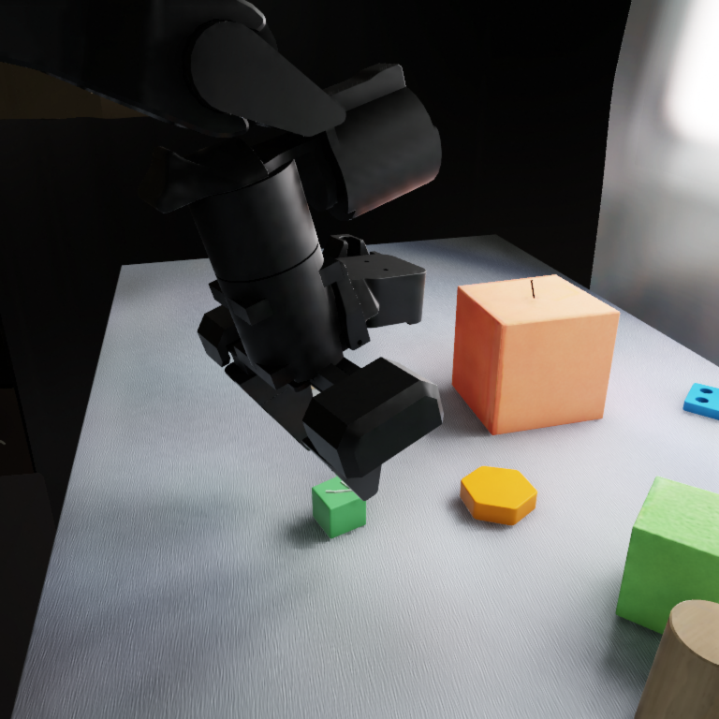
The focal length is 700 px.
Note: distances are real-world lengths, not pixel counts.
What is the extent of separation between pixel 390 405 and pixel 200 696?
17.2 cm

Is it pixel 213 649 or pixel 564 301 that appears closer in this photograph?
pixel 213 649

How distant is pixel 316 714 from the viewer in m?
0.333

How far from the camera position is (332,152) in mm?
340

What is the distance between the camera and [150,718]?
0.332 m

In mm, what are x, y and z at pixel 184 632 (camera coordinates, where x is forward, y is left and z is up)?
(380, 95, -149)

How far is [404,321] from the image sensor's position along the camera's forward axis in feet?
1.331

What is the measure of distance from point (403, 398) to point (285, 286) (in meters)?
0.081

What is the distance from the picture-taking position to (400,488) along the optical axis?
50.2 centimetres

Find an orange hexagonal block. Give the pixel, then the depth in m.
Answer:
(514, 496), 0.468 m

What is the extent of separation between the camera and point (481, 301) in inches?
22.54

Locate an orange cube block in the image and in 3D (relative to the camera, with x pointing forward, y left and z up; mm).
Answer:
[505,339], at (532, -111, 15)

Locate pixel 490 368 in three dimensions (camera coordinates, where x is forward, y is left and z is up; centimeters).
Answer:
(55.6, -10.4, -0.7)

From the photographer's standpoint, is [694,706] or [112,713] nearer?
[694,706]

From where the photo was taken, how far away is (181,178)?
31.4cm

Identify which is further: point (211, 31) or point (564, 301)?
point (564, 301)

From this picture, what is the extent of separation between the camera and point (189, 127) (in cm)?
29.6

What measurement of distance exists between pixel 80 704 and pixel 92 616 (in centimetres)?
5.9

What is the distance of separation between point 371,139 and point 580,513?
0.945 ft

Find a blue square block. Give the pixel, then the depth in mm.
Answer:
[695, 403], 596 mm
